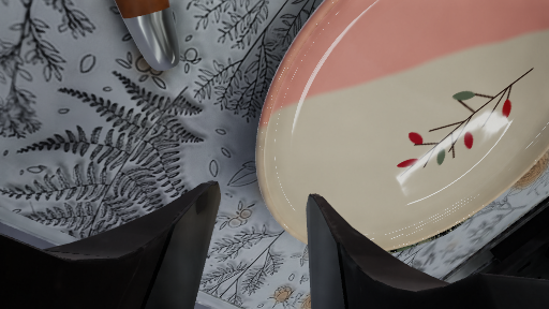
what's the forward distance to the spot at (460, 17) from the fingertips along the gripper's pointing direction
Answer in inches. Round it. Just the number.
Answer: 3
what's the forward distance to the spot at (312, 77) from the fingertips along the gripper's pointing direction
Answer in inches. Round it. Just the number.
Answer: 2
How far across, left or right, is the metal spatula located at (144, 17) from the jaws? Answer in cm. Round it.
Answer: 6 left
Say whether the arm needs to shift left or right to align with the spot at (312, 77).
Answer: right
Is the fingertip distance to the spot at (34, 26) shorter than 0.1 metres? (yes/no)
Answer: no
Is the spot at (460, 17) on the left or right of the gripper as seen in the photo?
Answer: right
